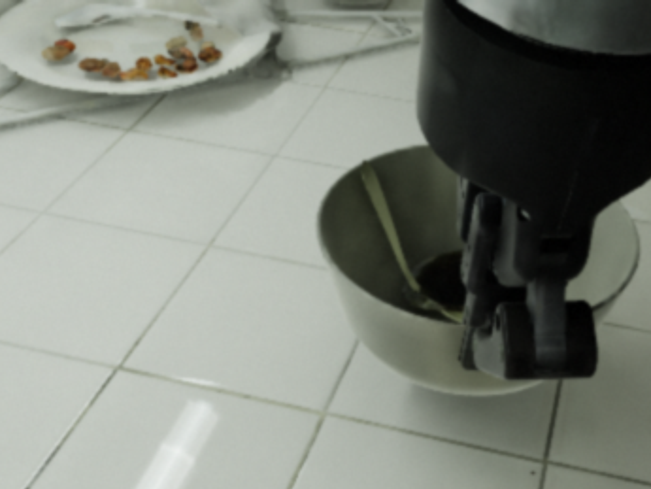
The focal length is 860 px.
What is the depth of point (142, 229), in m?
0.534
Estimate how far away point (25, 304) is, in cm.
47.6
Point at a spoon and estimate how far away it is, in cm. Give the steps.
Position in the image: (372, 184)
Opposite edges: (362, 160), (415, 292)
Span in the image = sqrt((415 - 362)^2 + (292 - 160)^2) = 142 px
Actual span: about 7.1 cm
Distance from the camera = focal length * actual span / span in the image = 860 * 7.1 / 142 = 43.0 cm
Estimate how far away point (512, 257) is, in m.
0.246
